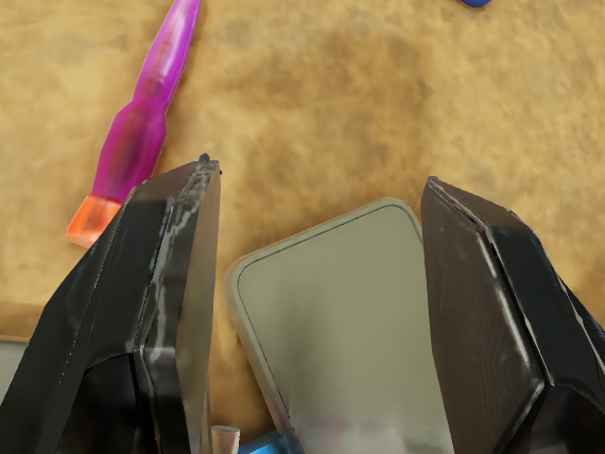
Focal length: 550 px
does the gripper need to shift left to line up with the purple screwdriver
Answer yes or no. Yes
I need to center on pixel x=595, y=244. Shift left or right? right
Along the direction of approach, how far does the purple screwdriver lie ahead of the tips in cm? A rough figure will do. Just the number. 6
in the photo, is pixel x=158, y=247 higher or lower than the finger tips Lower
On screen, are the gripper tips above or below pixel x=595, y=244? Above
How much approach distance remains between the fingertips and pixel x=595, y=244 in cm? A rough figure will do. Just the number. 11
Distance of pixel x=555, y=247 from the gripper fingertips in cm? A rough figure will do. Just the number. 18
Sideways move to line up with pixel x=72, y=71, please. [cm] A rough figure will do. left by 9
